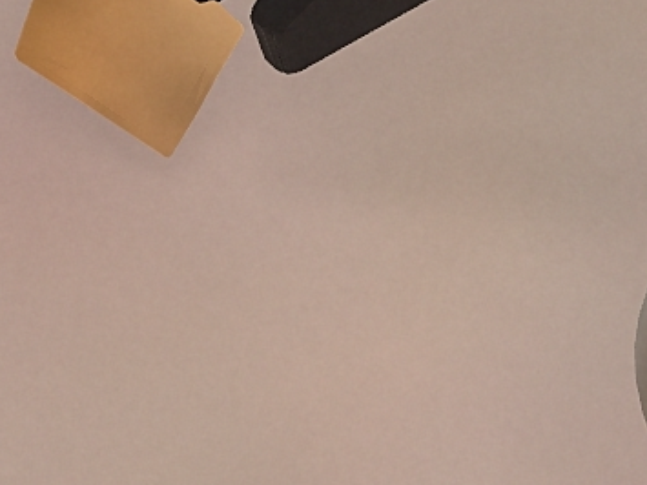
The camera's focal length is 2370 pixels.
Input: what is distance of the surface at <124, 0> to the camera
1) 24.9 centimetres
2) 44.7 centimetres
Output: 1
Input: Need depth of the surface at <184, 77> from the camera.
1) 24.6 centimetres
2) 12.9 centimetres
3) 6.8 centimetres
4) 3.5 centimetres
Output: 1
Input: What's the distance to the surface at <150, 123> from the camera position?
1) 12.2 centimetres
2) 48.4 centimetres
3) 24.3 centimetres
4) 6.1 centimetres
Output: 3
Input: Find the distance between the surface at <144, 112> and the surface at <33, 68>.
Output: 1.3 centimetres
Input: The surface at <292, 46> is how far from the camera?
1) 24.3 centimetres
2) 49.6 centimetres
3) 101.0 centimetres
Output: 1
Input: Can you estimate how far the surface at <124, 0> is from the surface at <150, 123>?
1) 6.8 centimetres
2) 3.1 centimetres
3) 1.4 centimetres
4) 14.9 centimetres
Output: 3
Input: How far is the surface at <119, 50> from me, looking through this camera?
1) 36.9 centimetres
2) 16.3 centimetres
3) 10.9 centimetres
4) 24.5 centimetres
Output: 4
